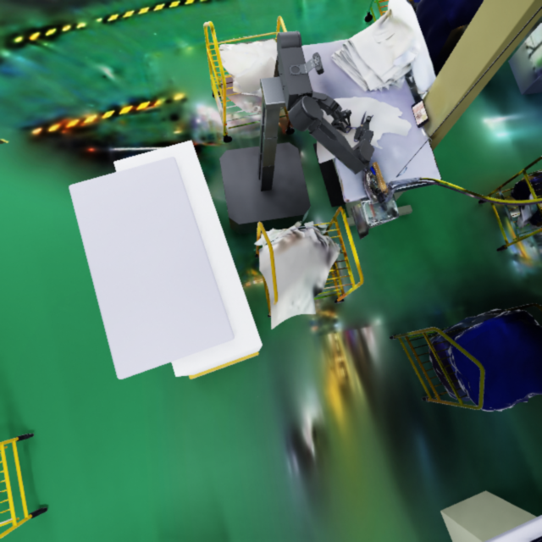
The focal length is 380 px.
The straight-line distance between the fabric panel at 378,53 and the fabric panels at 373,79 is 0.16m.
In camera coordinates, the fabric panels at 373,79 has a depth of 2.38m.
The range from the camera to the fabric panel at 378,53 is 2.37m.
